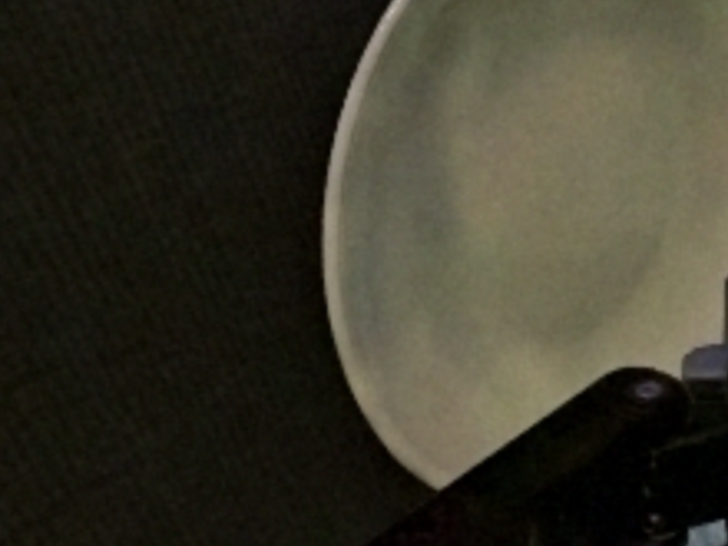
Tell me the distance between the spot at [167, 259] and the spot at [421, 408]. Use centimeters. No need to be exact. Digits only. 8
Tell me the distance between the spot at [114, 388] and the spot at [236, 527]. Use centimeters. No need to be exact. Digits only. 5
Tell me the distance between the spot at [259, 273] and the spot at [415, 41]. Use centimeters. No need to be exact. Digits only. 7
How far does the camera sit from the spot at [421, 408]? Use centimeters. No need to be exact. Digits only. 24
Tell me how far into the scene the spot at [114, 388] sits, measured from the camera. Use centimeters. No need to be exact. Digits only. 21
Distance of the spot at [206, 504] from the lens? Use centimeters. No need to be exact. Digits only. 23
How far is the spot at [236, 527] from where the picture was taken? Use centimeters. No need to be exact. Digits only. 24
